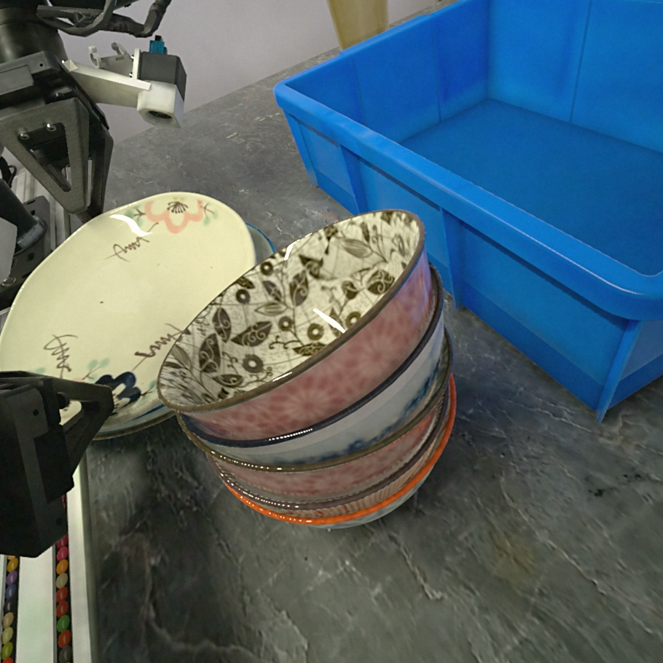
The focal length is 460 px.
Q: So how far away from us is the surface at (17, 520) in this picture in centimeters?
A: It's about 17.0cm away.
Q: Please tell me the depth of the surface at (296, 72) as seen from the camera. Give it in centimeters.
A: I'd estimate 73.0cm.
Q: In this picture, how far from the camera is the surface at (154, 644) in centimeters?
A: 21.4cm, roughly.
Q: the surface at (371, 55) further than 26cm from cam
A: yep
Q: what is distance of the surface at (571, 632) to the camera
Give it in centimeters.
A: Looks like 18.5cm.
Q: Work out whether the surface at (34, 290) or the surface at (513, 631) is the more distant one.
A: Looks like the surface at (34, 290).
